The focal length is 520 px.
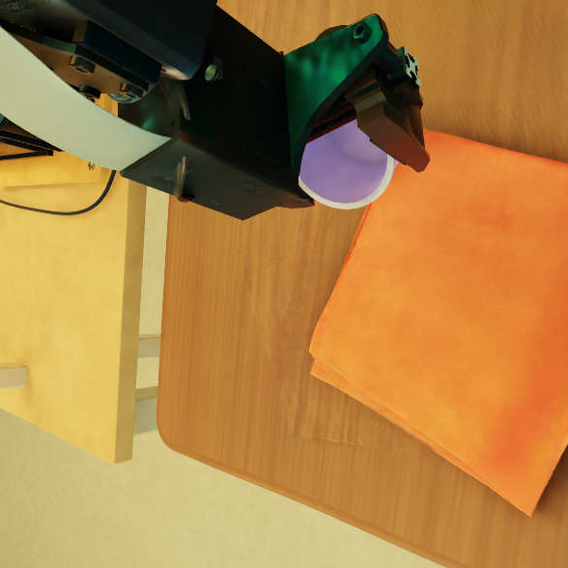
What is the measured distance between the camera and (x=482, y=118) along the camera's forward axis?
25.5cm

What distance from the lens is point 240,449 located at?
0.352 m

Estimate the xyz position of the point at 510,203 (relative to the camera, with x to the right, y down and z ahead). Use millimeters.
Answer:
(105, -36, 233)

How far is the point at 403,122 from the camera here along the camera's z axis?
175 mm

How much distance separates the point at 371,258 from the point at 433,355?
0.207ft

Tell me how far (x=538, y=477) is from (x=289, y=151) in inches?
6.87

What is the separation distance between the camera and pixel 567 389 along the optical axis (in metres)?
0.210

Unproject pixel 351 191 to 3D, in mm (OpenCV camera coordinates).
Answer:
(32, -40, 238)

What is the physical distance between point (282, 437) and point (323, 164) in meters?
0.176

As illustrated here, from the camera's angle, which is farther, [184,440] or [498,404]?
[184,440]

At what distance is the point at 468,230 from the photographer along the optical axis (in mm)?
248

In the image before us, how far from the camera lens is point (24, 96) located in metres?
0.125

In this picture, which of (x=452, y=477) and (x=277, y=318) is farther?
(x=277, y=318)

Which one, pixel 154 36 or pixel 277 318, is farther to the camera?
pixel 277 318

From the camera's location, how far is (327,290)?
31.0cm

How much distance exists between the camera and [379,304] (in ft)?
0.908

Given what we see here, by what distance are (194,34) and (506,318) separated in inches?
7.07
